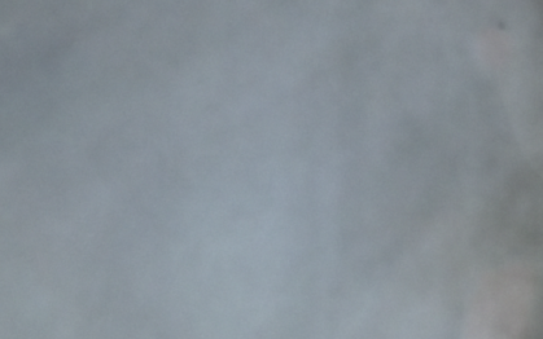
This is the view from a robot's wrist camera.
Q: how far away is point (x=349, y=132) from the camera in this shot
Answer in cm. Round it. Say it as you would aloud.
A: twenty-two centimetres
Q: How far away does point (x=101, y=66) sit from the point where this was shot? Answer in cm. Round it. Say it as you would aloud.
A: twenty-three centimetres
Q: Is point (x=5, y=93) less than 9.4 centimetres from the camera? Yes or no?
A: no
